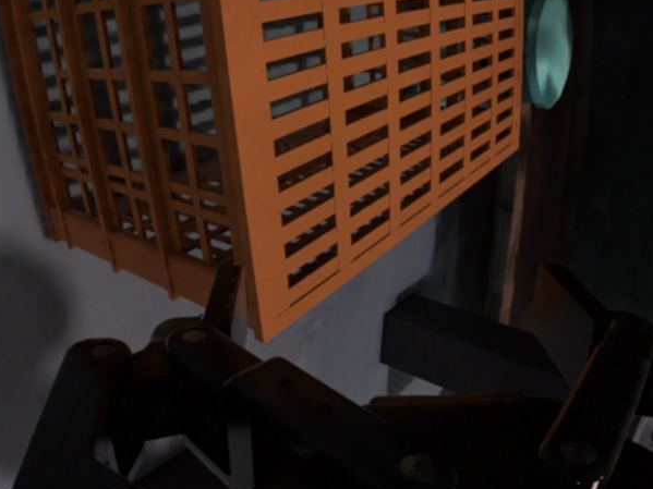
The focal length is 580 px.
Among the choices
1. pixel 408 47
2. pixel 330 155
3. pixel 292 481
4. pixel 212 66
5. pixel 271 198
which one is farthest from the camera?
pixel 408 47

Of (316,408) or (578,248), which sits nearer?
(316,408)

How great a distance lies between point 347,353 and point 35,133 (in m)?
0.713

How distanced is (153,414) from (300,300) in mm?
270

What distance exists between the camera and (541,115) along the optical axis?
1.286 metres

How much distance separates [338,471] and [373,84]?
344 millimetres

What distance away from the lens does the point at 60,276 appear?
52.7 centimetres

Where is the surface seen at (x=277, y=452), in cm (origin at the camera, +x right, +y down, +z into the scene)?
(-0.9, 3.8, 10.0)

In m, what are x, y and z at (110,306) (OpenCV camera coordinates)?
(-0.231, 0.066, 0.588)

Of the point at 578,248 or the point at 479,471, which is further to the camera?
the point at 578,248

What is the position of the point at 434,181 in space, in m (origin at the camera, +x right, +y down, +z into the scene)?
(0.095, -0.056, 0.504)

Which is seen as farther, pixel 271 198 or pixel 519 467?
pixel 271 198

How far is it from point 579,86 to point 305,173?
3.969ft

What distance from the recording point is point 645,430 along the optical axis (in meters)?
0.828

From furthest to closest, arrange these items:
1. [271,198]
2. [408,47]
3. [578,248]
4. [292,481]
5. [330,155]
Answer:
1. [578,248]
2. [408,47]
3. [330,155]
4. [271,198]
5. [292,481]

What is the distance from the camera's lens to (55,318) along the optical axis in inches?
20.95

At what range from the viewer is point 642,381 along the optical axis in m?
0.093

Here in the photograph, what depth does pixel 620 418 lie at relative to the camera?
0.082 meters

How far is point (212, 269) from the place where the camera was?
0.369 meters

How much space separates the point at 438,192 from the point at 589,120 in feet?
4.400

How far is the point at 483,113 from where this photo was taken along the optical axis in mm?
565

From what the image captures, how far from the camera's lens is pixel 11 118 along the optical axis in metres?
0.446

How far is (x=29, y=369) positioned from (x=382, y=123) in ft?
1.353
